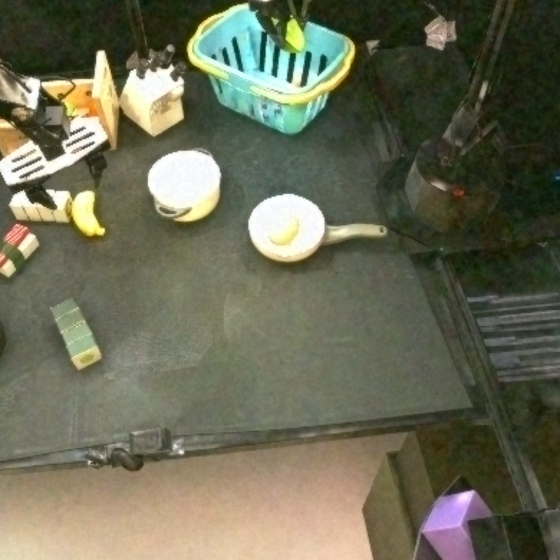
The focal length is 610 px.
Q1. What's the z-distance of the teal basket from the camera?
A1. 112.5 centimeters

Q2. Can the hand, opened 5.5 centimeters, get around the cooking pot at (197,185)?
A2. no

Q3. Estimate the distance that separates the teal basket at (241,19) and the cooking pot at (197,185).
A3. 34.0 centimeters

